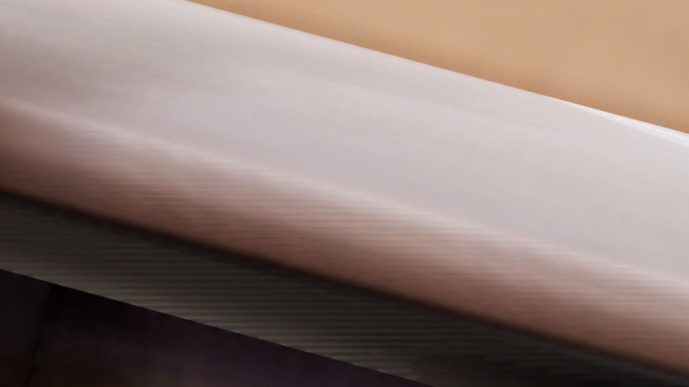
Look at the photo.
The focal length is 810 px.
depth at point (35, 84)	3.9 centimeters
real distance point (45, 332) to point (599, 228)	13.9 centimeters
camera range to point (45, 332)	15.7 centimeters
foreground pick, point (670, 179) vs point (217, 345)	point (670, 179)
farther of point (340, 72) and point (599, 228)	point (340, 72)
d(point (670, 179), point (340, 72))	3.6 centimeters
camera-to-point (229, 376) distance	15.7 centimeters
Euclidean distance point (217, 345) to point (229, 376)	0.7 centimeters
